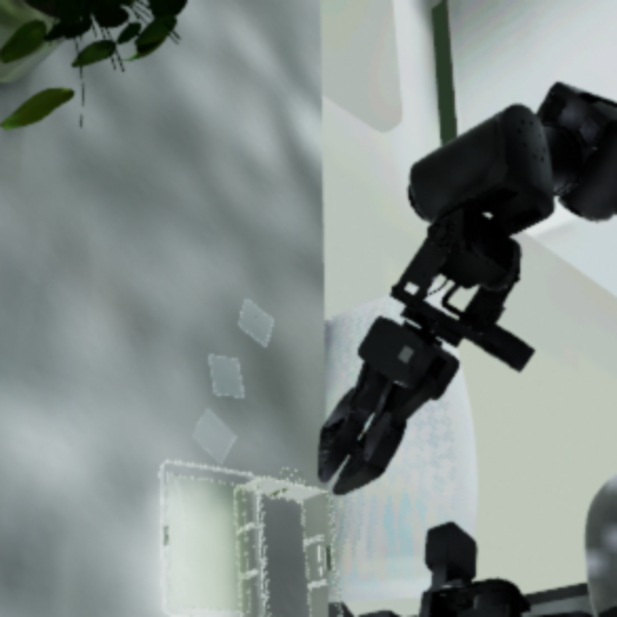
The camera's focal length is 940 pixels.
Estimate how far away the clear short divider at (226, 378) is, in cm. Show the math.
Real size ≈ 5.1 cm
Opposite edges: (223, 355), (229, 395)
Apparent size = √((229 − 223)² + (395 − 355)²) = 40 px
Distance from the camera = focal length × real size ÷ apparent size = 940 × 5.1 ÷ 40 = 119.8 cm
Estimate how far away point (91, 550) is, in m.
0.942
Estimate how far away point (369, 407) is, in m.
0.938
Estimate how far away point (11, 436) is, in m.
0.923
